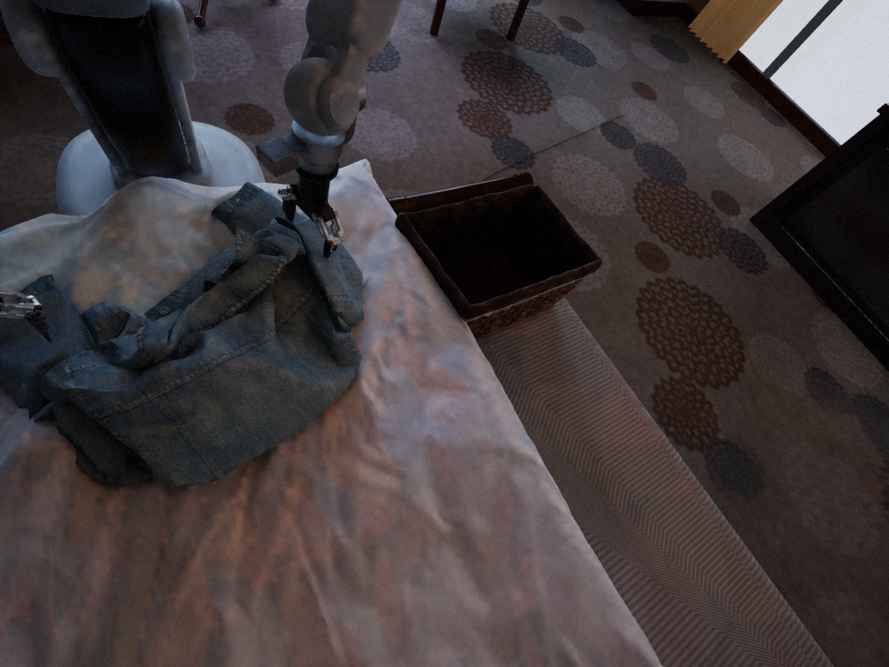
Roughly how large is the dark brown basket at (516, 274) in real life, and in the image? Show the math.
Physical size ~ 35.5 cm
Opposite edges: (468, 200), (545, 309)
Apparent size = sqrt((545 - 468)**2 + (309 - 200)**2) = 133 px
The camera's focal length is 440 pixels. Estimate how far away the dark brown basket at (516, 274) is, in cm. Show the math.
Depth = focal length * physical size / apparent size = 440 * 35.5 / 133 = 117.4 cm
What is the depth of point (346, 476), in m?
0.74
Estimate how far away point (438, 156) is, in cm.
213.4
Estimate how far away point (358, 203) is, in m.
1.02
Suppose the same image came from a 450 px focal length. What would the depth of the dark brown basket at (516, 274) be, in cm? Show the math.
Depth = focal length * physical size / apparent size = 450 * 35.5 / 133 = 120.1 cm
